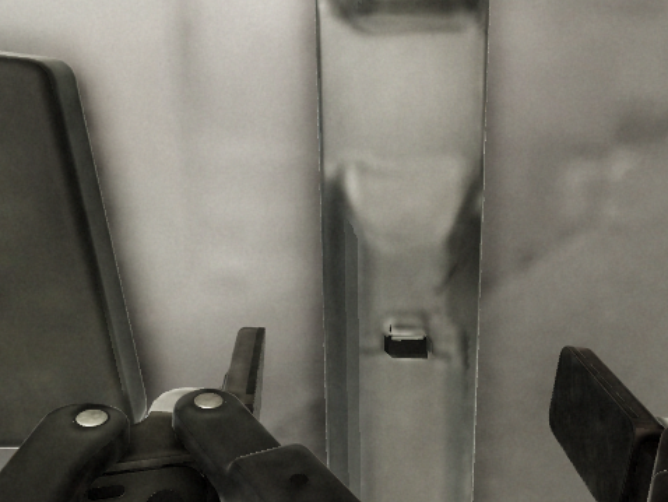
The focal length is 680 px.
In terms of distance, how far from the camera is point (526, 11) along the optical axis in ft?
0.640

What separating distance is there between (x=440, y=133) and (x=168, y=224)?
3.49 inches

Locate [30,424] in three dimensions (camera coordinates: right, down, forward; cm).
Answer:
(-9.3, 5.3, 20.4)

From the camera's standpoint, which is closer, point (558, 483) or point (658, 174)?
point (658, 174)

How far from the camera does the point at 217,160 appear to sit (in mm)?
205

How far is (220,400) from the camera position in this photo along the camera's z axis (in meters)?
0.115

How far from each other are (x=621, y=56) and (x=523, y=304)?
7.9 cm

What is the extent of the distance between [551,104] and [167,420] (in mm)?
145

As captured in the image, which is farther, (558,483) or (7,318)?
(558,483)

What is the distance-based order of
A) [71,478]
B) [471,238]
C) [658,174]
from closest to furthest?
[71,478] < [471,238] < [658,174]

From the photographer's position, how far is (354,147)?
7.22 inches

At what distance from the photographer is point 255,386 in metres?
0.129

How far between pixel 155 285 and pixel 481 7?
12.7cm

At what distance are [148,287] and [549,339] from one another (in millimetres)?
131

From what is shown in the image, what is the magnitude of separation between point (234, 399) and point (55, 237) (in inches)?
3.83

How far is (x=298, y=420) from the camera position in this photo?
23.2 centimetres

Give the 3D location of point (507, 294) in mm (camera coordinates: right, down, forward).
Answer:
(55, 14, 220)

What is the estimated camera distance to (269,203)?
0.210m

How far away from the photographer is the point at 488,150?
8.12 inches

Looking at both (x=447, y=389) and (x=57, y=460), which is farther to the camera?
(x=447, y=389)

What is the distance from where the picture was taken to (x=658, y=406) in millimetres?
233

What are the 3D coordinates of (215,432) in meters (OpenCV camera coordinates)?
(-0.019, 0.028, 0.106)

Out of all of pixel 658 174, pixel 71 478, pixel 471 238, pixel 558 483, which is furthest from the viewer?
pixel 558 483
